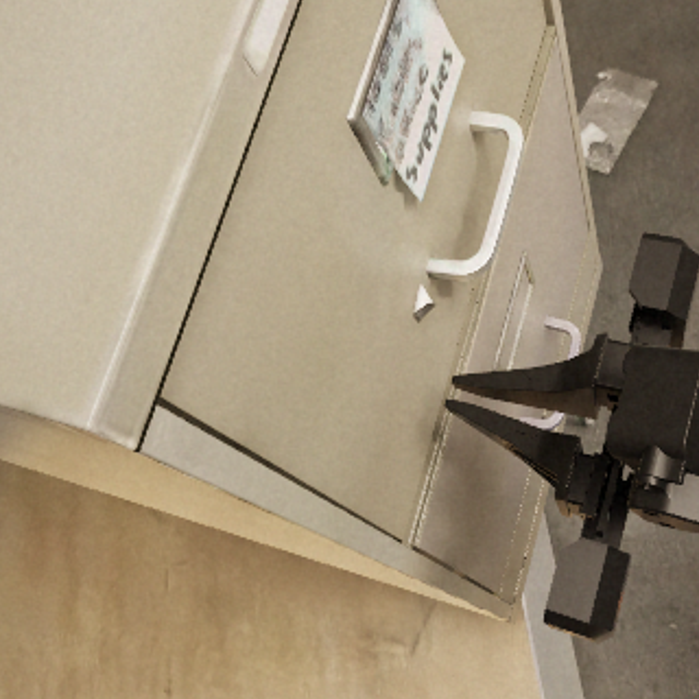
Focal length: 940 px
Estimate depth: the white paper note near 416,51.
Answer: Looks like 40.0 centimetres.
Estimate depth: the flat grey packaging near 619,103.
Answer: Looks like 205.1 centimetres.
Estimate depth: the point at 247,368.
Answer: Looks like 31.8 centimetres.
Estimate depth: the point at 180,27.
Answer: Looks like 27.1 centimetres.
Estimate depth: the point at 680,575.
Answer: Looks like 172.5 centimetres.
Estimate depth: the point at 306,403.
Answer: Looks like 37.1 centimetres.
Seen from the camera, which is farther off, the point at 243,612 or the point at 44,302?
Answer: The point at 243,612, I'd say.
How far are the point at 180,27 and the point at 503,612 from each other?
Answer: Roughly 69.9 centimetres.
